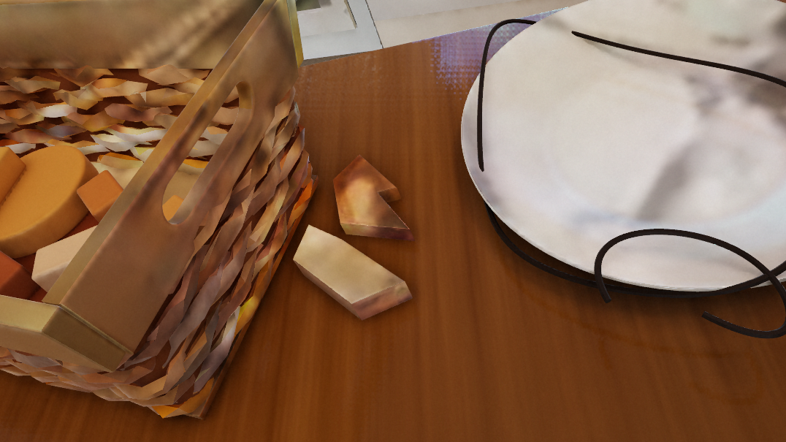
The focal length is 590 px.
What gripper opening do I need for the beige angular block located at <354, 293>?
About 29 millimeters across.
